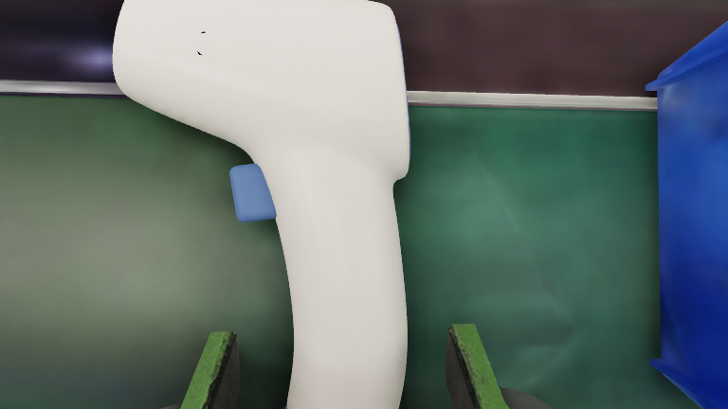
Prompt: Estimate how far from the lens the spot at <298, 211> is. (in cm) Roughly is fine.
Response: 14 cm

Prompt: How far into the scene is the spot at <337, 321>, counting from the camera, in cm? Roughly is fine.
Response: 14 cm

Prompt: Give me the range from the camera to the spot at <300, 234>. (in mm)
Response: 142 mm

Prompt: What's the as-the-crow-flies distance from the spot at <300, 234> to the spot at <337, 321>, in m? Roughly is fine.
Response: 0.03 m

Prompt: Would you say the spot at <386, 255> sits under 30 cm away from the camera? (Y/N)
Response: Y

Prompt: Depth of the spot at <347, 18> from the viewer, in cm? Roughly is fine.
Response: 14 cm

